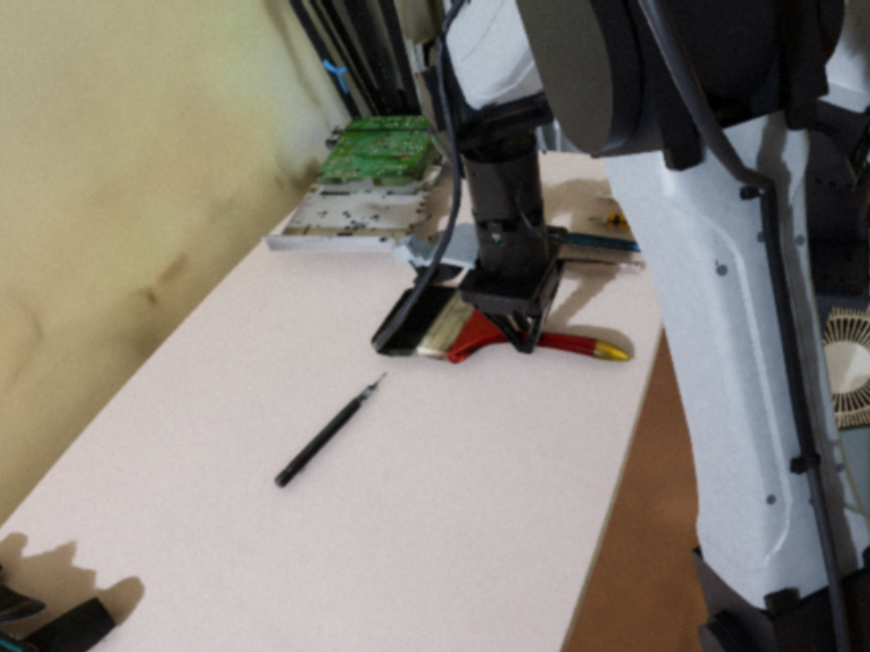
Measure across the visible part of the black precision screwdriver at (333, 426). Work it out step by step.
True span: about 14.0 cm
Edges: (277, 485), (386, 372)
Span in pixels = sqrt((386 - 277)^2 + (485 - 372)^2) = 157 px
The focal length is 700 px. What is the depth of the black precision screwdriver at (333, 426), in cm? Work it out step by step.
Depth = focal length * true span / span in pixels = 700 * 14.0 / 157 = 62.4 cm
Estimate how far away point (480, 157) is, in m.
0.509
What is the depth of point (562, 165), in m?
0.881
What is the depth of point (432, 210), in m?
0.844
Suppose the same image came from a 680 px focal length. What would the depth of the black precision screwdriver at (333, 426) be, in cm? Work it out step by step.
Depth = focal length * true span / span in pixels = 680 * 14.0 / 157 = 60.6 cm
